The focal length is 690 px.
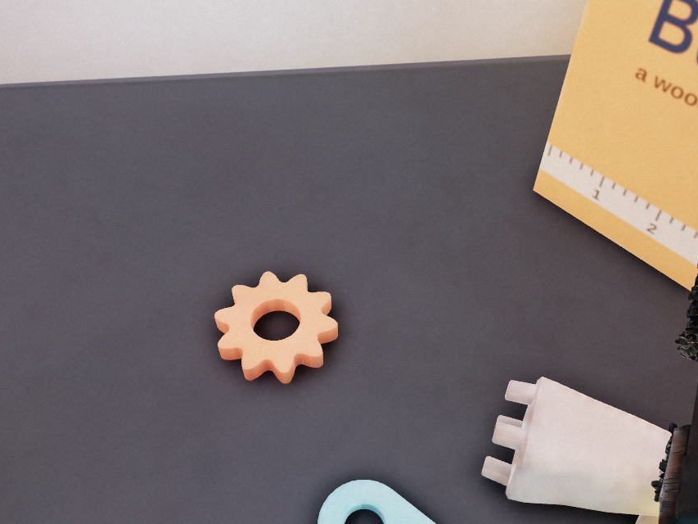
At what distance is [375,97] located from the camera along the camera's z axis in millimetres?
417

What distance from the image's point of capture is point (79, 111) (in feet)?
1.347

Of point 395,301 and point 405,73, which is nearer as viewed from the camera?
point 395,301

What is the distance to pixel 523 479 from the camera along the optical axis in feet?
0.802

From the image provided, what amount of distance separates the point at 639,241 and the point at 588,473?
13.7cm

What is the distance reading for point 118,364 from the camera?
0.302 metres

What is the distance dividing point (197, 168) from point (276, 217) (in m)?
0.059

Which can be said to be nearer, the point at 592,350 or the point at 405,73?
the point at 592,350

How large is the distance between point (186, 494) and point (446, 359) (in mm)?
121

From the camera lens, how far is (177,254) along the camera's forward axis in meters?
0.341

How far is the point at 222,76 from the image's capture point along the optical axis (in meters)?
0.431

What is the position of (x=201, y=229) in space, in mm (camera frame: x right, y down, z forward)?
(-75, -16, 351)

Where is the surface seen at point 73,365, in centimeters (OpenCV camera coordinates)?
(-12.1, 4.5, 30.2)

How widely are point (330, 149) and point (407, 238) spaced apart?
0.078 metres

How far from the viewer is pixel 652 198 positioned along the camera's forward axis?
31.2 centimetres

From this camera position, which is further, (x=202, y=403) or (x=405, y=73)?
(x=405, y=73)

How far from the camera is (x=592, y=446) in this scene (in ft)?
0.793
